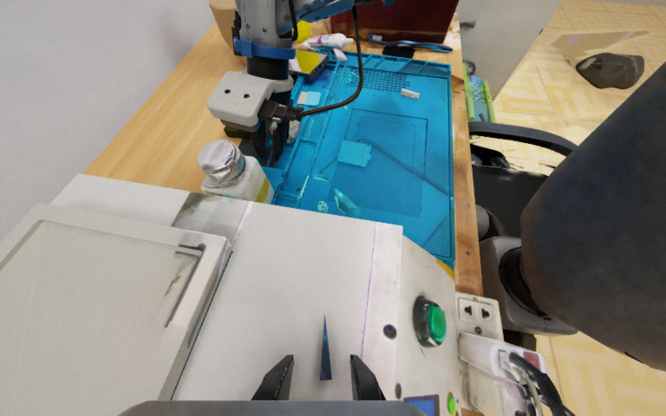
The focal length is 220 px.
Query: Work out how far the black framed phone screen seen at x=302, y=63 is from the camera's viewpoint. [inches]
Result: around 17.9 inches
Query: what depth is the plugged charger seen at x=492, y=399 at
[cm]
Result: around 17.0 centimetres
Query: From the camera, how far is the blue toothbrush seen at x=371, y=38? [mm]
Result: around 504 millimetres
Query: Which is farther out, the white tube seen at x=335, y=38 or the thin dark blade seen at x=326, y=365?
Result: the white tube
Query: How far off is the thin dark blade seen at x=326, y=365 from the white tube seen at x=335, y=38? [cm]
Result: around 56.8 centimetres
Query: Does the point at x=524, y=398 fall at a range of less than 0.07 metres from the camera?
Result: no
